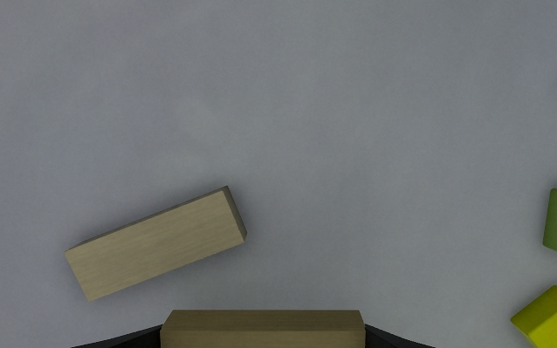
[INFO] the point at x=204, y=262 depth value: 6.9 inches
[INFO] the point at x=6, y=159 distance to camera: 6.7 inches
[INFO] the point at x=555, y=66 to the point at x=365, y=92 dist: 3.4 inches
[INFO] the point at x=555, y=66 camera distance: 6.4 inches
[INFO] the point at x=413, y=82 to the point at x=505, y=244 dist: 3.5 inches
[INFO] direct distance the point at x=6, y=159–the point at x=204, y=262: 3.9 inches
